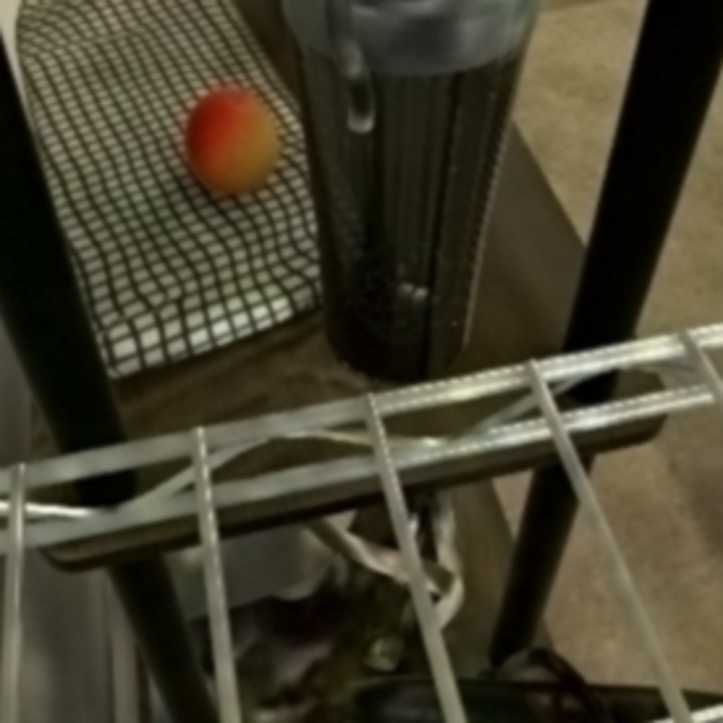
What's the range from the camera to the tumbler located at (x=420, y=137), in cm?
32.2 cm

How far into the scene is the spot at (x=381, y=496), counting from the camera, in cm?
43.6 cm

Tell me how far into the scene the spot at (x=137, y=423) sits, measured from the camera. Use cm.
45.2 cm

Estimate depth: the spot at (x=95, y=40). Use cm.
60.9 cm

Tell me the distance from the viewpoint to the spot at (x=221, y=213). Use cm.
50.9 cm

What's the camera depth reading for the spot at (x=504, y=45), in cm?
29.9 cm

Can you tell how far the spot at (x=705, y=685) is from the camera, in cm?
110.2 cm

